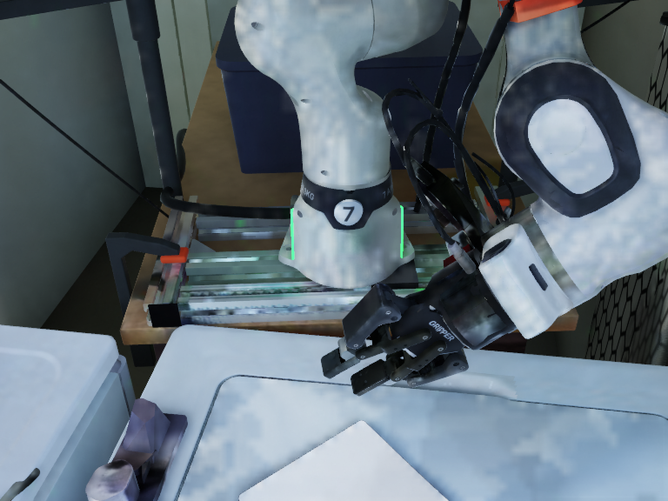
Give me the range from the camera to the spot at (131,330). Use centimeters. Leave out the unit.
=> 90.6
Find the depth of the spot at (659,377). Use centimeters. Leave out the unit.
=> 80.8
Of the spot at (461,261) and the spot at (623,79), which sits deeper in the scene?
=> spot at (623,79)
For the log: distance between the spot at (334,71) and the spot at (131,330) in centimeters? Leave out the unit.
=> 43.4
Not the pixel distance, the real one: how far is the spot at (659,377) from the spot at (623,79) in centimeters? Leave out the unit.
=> 101.5
